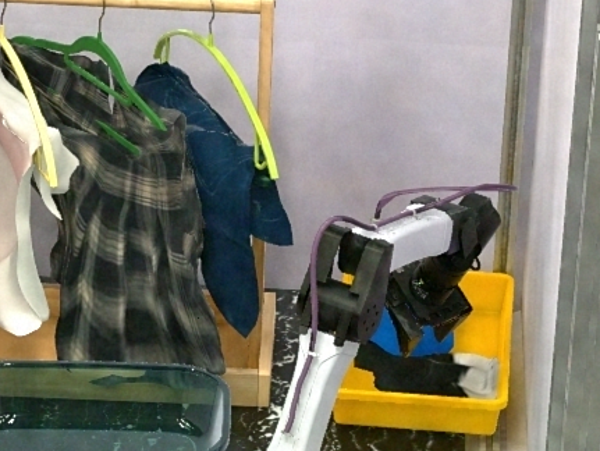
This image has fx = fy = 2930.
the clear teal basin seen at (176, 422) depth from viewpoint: 4.03 meters
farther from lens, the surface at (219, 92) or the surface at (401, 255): The surface at (219, 92)
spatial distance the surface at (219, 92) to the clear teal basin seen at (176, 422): 0.53 meters
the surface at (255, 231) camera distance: 3.92 meters
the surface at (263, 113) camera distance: 3.98 meters
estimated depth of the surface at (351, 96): 4.26 meters
